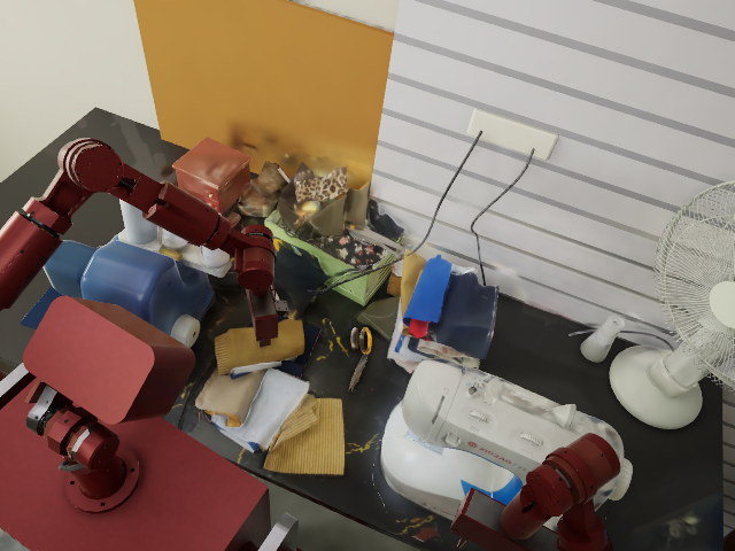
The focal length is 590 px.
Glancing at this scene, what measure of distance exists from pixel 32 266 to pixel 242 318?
0.57 metres

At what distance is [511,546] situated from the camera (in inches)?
31.66

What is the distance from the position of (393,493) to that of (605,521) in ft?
1.39

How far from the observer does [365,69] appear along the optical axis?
1290 millimetres

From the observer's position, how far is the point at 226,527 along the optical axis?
0.57 metres

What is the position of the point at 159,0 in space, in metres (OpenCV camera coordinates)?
(-0.486, -0.641, 1.365)

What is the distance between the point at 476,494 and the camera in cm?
82.8

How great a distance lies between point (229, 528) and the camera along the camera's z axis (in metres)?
0.57

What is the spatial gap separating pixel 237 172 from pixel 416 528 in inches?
34.12

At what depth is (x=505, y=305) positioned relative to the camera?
146.4 cm

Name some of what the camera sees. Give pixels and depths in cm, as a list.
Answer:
- bright blue cloth (419,304): 124.9 cm
- fabric scraps (306,195): 141.9 cm
- dark navy cloth (472,300): 126.2 cm
- white table fan (656,400): 128.9 cm

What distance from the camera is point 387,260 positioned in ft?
4.60

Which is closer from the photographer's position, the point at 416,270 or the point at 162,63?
the point at 416,270

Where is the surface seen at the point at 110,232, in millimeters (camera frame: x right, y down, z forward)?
(-645, -108, 1471)

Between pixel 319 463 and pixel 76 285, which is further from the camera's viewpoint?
pixel 319 463

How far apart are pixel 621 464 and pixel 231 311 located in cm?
86.8

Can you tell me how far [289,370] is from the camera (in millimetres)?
1268

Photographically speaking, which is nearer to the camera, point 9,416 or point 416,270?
point 9,416
